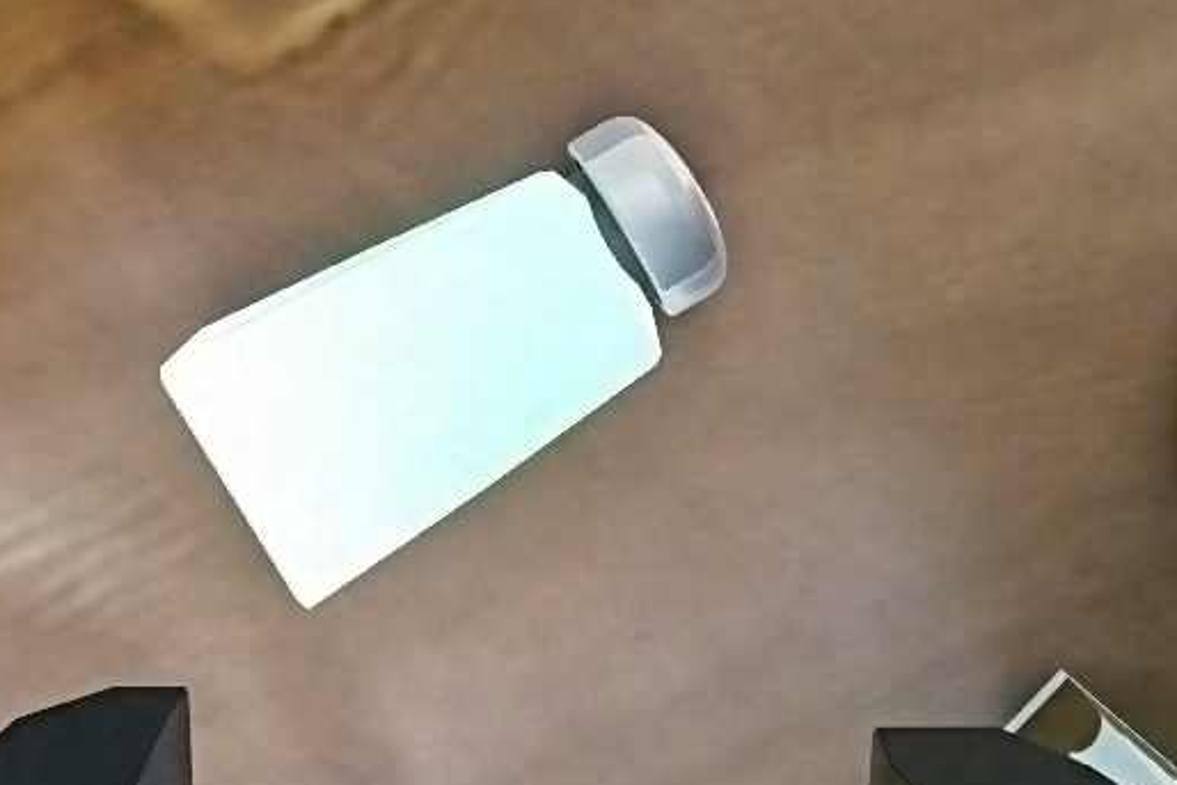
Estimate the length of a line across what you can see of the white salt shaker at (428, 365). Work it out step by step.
Real span ≈ 3.4 cm
Opposite edges: (359, 254), (498, 478)
Apparent span = sqrt((498 - 359)^2 + (478 - 254)^2) = 264 px
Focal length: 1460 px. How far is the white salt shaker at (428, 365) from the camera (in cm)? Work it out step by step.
Depth = focal length * real span / apparent span = 1460 * 3.4 / 264 = 18.8 cm
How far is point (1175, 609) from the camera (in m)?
0.222
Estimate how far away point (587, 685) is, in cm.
22.5
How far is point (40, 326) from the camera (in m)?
0.217
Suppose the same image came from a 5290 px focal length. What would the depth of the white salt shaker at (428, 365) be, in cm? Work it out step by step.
Depth = focal length * real span / apparent span = 5290 * 3.4 / 264 = 68.1 cm
